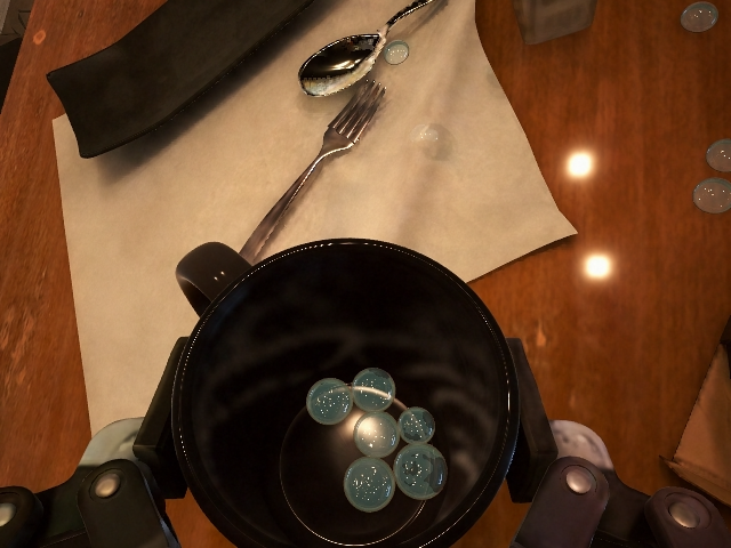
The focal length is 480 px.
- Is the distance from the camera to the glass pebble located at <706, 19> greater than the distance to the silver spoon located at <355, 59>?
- no
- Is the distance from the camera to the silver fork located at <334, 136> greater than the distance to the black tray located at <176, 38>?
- no
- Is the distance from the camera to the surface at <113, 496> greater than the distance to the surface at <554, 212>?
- no
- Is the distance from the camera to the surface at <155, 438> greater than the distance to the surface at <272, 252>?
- no
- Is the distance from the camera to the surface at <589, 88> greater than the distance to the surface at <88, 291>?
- no
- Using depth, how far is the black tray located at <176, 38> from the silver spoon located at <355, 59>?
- 0.156 m
